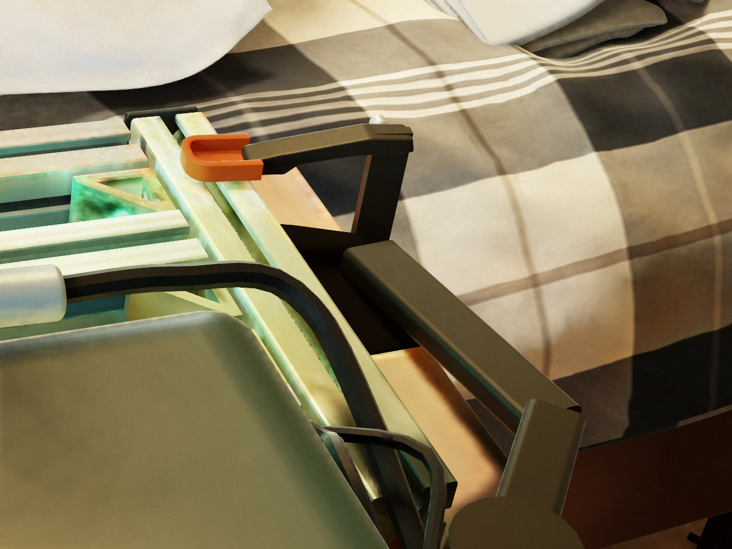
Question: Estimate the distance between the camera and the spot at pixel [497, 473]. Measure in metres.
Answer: 0.742 m or so.

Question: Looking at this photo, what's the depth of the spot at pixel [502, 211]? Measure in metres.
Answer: I'd say 1.107 m.

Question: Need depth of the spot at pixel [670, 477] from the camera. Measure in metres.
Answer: The spot at pixel [670, 477] sits about 1.359 m away.

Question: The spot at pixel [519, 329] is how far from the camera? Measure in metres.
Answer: 1.101 m from the camera.

